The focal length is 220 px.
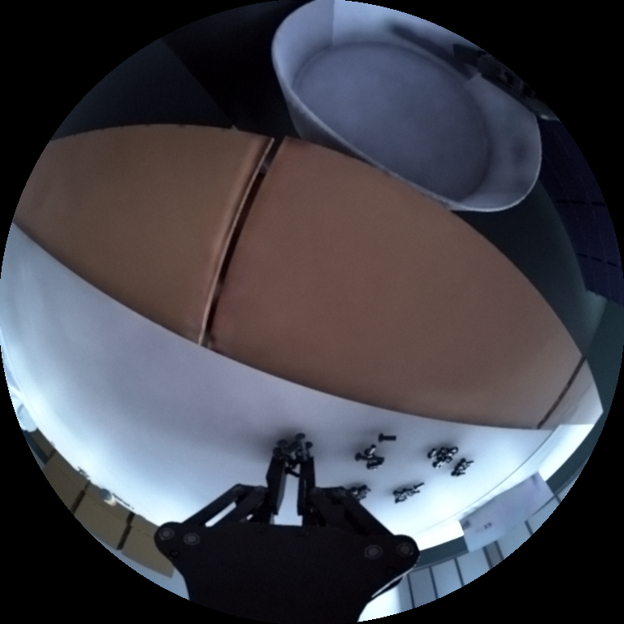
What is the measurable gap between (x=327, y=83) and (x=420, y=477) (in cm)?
28.7

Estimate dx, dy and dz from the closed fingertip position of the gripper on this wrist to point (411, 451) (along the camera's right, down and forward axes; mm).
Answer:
(71, -2, 0)

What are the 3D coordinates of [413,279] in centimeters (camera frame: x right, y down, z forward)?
(3.7, -1.2, 7.2)

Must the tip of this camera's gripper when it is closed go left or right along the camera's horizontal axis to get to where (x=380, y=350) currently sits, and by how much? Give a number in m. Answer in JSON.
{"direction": "right", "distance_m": 0.038}

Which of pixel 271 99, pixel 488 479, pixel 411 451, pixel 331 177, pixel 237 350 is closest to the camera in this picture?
pixel 331 177

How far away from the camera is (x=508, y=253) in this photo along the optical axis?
78.9cm

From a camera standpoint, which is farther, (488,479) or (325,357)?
(488,479)

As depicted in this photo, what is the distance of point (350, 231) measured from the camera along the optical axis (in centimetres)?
6.7

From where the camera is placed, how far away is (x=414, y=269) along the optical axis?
0.071m

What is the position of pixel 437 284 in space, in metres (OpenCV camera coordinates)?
(0.048, -0.010, 0.073)

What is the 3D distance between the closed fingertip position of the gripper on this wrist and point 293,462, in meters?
0.011

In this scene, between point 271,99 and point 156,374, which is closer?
point 156,374

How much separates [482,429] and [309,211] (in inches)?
6.70

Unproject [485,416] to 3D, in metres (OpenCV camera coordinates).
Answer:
(0.119, 0.072, 0.102)

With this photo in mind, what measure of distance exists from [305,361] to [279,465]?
62 mm

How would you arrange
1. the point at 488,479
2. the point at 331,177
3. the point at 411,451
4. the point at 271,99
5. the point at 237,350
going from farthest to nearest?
the point at 488,479 → the point at 271,99 → the point at 411,451 → the point at 237,350 → the point at 331,177

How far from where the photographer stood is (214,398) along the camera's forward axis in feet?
0.287

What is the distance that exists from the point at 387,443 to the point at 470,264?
9.8cm

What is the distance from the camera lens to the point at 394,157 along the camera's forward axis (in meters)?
0.101

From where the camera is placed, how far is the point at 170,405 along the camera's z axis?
9.1 centimetres

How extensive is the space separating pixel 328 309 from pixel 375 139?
0.360 ft

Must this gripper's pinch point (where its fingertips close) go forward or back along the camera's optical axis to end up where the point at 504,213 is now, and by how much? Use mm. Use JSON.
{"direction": "forward", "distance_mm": 616}

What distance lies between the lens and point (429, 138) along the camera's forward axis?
0.094 metres

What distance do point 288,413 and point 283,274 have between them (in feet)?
0.201

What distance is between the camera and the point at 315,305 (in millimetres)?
76

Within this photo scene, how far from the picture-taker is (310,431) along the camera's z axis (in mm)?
94
